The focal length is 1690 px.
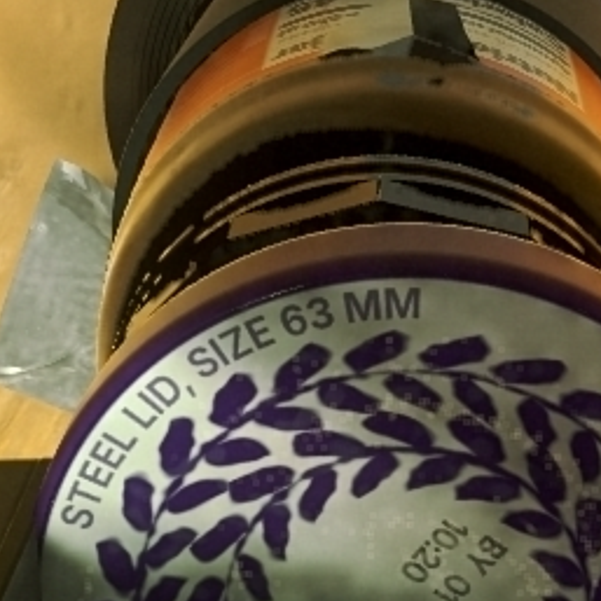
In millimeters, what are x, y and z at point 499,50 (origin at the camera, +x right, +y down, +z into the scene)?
(24, -30, 201)

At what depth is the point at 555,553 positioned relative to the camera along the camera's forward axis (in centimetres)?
14.3

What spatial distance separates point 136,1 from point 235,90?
10.0cm

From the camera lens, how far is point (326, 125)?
0.180 metres

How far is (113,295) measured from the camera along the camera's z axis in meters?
0.191

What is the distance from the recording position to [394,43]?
197 millimetres

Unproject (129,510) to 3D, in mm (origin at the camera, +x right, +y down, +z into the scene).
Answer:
(-14, 18, 143)

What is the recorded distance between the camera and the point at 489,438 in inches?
5.49

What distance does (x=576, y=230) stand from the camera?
17.3 centimetres

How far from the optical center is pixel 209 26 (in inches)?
9.12

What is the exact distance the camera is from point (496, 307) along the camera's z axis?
13.4 centimetres

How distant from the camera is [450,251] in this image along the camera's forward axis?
135mm

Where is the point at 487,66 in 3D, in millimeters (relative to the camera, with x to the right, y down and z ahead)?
(22, -27, 194)
